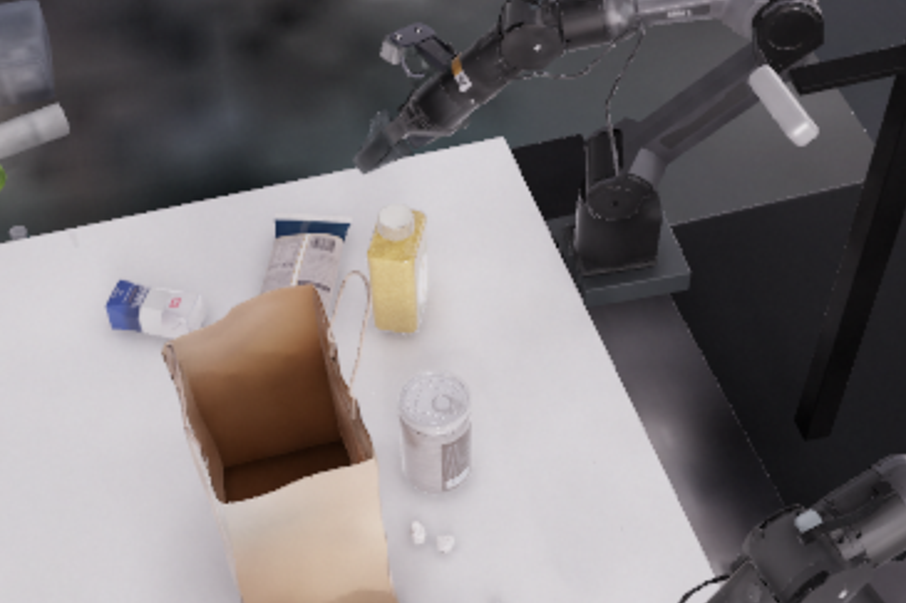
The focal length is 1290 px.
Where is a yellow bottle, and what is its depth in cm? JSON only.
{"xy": [395, 271], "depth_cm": 138.9}
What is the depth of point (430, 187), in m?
1.63
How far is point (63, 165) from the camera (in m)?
2.72
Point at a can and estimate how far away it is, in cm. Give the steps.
Pixel: (445, 395)
Edge pixels: (397, 402), (471, 402)
Span in pixels = 471 - 397 = 74 px
Actual span ≈ 7.2 cm
Depth = focal length × actual span / span in pixels = 1290 × 7.2 / 74 = 125.5 cm
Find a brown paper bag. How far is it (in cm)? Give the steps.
Pixel: (279, 522)
Edge pixels: (203, 484), (372, 442)
Span in pixels = √((372 - 203)² + (484 - 442)²) = 174 px
Actual span ≈ 14.3 cm
Depth = focal length × actual span / span in pixels = 1290 × 14.3 / 174 = 106.0 cm
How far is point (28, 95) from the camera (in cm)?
285.1
